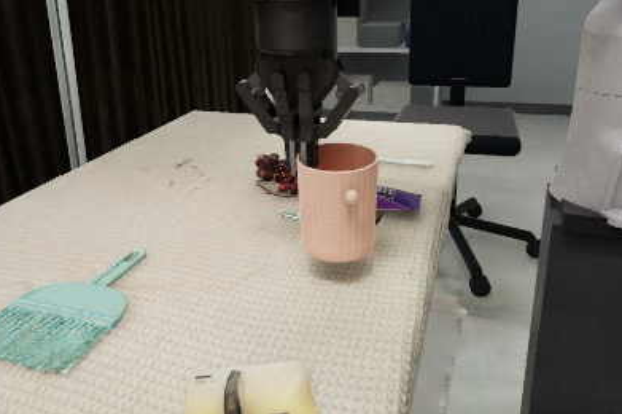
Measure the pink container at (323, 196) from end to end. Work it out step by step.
Real size ≈ 12.1 cm
Edge pixels: (338, 143), (338, 262)
Size in the image = 262 - 143 = 119 px
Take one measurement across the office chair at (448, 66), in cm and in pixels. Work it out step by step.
Real size ≈ 41.0 cm
Edge pixels: (409, 66), (511, 66)
Size in the image = 511 - 409 = 102 px
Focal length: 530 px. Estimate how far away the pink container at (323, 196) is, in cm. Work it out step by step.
Distance = focal length · real size / size in the image = 530 · 12.1 / 119 = 53.9 cm
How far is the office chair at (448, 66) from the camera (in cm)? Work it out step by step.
Distance = focal length · real size / size in the image = 530 · 41.0 / 102 = 213.0 cm
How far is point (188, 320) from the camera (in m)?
0.485
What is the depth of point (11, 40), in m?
0.956
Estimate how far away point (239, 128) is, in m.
1.093
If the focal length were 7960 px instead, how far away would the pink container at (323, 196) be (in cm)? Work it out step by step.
Distance = focal length · real size / size in the image = 7960 · 12.1 / 119 = 809.4 cm
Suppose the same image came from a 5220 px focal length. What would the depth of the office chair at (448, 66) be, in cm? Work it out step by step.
Distance = focal length · real size / size in the image = 5220 · 41.0 / 102 = 2098.2 cm
